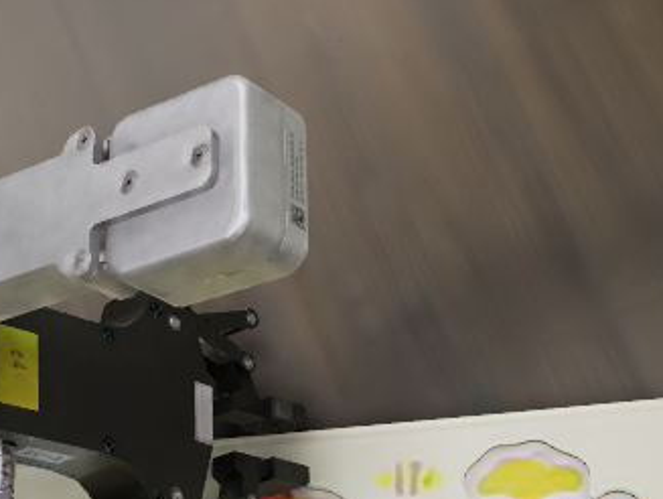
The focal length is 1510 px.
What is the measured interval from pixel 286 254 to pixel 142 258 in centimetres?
3.2

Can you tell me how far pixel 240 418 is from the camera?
52.8 centimetres

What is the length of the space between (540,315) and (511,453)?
54 mm

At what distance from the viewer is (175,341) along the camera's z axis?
1.636ft

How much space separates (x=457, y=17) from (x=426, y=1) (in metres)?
0.015

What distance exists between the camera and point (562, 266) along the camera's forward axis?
1.846 feet

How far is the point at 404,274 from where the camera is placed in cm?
57.0

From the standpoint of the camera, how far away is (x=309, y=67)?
61.3cm

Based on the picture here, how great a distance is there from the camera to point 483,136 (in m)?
0.589

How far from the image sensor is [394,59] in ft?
1.997

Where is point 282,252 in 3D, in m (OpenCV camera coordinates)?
(-0.011, 0.001, 0.330)

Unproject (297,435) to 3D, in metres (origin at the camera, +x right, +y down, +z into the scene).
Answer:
(-0.012, 0.067, 0.544)

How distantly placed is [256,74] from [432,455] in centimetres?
17.8

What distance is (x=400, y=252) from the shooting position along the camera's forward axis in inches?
22.61

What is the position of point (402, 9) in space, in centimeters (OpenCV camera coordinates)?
(2.9, -9.7, 61.8)

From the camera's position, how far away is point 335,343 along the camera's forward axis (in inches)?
22.16
